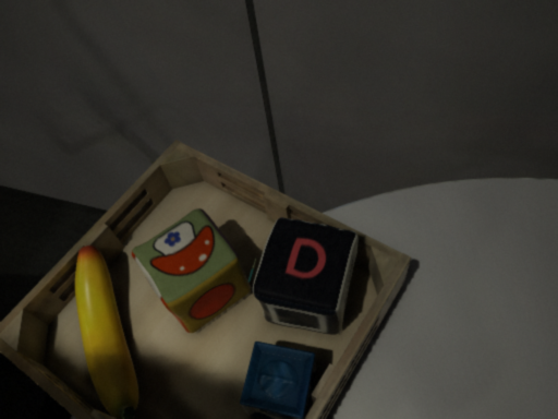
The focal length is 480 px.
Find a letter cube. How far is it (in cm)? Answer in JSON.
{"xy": [317, 289], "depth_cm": 41.5}
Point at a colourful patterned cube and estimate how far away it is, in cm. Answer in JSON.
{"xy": [195, 280], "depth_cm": 43.3}
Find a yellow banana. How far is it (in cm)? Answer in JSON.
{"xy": [101, 364], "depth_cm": 44.4}
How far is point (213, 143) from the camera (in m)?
1.021
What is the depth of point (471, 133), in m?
0.771
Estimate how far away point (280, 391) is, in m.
0.400
